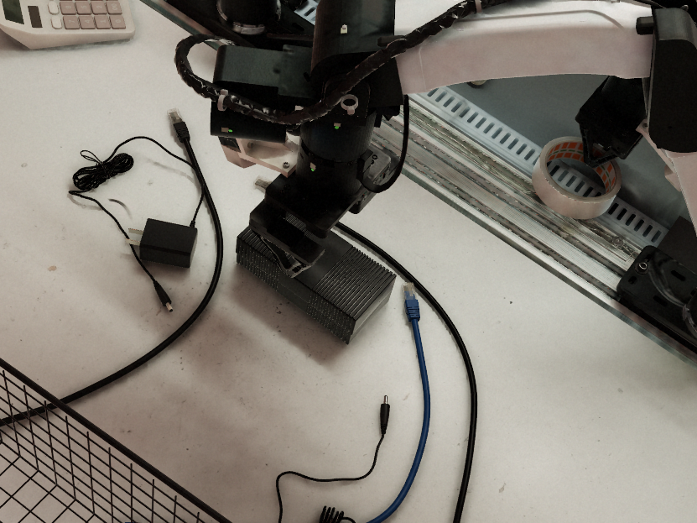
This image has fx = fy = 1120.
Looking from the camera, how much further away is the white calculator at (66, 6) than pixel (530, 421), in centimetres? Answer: about 17.7 cm
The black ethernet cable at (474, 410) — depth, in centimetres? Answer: about 103.1 cm
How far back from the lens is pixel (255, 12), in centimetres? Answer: about 121.8 cm
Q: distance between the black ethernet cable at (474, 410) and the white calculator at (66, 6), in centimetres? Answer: about 61.9 cm
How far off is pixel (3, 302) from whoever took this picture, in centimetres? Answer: about 104.5 cm
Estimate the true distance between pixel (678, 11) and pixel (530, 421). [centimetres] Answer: about 44.1 cm
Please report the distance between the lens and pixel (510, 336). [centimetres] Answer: about 109.5 cm
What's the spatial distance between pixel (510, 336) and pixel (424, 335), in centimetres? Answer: about 8.6 cm
